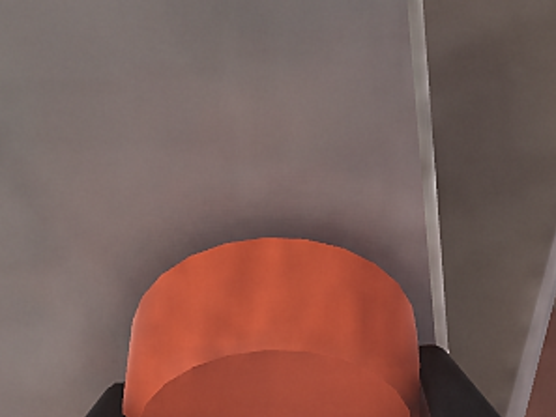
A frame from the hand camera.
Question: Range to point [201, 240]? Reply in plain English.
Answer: Roughly 0.114 m.

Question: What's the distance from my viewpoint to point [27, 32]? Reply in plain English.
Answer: Close to 0.097 m.

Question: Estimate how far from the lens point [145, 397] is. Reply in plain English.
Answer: I'd say 0.102 m.

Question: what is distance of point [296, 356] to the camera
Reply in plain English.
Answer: Around 0.098 m.

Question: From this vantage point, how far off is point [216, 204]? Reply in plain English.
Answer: Depth: 0.110 m.

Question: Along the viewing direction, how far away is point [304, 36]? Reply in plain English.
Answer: It's roughly 0.097 m from the lens.

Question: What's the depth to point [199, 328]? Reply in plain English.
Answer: Close to 0.100 m.

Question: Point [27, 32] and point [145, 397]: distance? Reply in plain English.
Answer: Close to 0.034 m.

